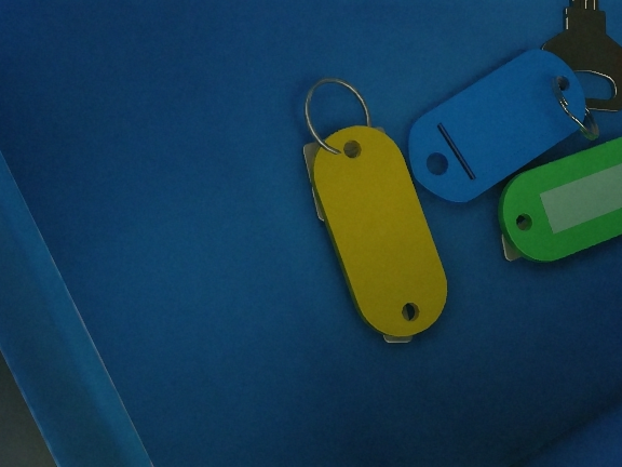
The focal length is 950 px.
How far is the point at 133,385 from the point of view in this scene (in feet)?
0.645

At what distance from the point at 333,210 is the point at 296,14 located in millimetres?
46

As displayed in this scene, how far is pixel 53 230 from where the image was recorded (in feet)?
0.641

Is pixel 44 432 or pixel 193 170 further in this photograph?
pixel 193 170

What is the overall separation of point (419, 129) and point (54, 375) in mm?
140

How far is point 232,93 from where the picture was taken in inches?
8.23

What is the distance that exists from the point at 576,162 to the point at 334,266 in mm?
64

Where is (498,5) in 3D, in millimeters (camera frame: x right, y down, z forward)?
(45, -55, 230)

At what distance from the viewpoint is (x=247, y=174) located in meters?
0.208

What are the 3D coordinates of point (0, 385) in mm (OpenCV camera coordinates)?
(-62, 31, 193)

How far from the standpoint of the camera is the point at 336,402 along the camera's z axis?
0.208 metres

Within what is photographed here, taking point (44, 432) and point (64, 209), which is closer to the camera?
point (44, 432)

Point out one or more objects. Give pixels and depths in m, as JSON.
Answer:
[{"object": "yellow key tag", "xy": [397, 267], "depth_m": 0.210}]

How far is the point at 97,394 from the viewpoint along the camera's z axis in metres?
0.092

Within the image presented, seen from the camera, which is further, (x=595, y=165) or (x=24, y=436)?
(x=595, y=165)

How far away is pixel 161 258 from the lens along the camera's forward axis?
201 mm

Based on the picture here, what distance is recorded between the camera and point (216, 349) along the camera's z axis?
0.202 meters

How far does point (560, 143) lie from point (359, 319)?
67 mm
